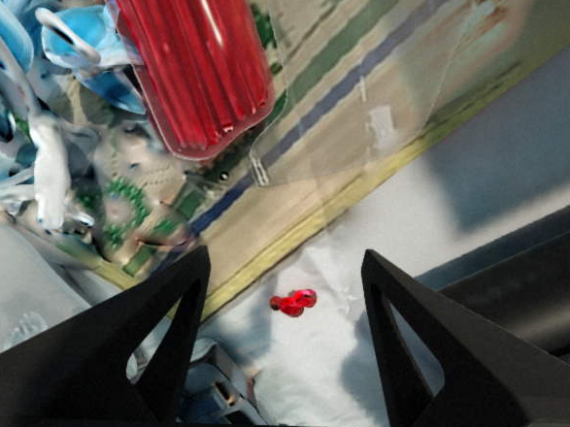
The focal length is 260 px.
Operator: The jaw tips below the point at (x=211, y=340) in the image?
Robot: no
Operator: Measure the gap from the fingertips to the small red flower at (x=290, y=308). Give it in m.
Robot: 0.15
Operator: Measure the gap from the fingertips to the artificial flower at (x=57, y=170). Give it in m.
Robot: 0.14
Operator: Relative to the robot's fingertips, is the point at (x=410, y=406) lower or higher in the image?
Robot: lower
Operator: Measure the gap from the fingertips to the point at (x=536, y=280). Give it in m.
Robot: 0.17
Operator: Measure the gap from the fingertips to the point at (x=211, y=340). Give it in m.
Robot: 0.23
